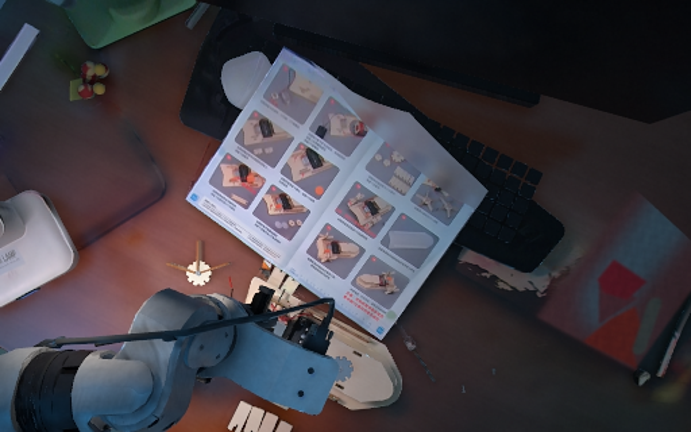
The spot at (53,377) vs the instruction sheet at (356,242), which is nearer the lens? Answer: the spot at (53,377)
Is the spot at (522,45) nearer the camera than the partly assembled paddle wheel at (197,269) is? Return a boolean. Answer: true
If I'm looking through this camera, how far away is the computer mouse at (238,88) (centimetres)? Answer: 62.8 centimeters
distance from the spot at (274,223) to the computer mouse at (238,88) (centimetres)? Answer: 15.8 centimeters
By how much does the camera's distance to the spot at (228,176) exceed its distance to the spot at (294,388) (centimetres)? Answer: 19.4 centimeters
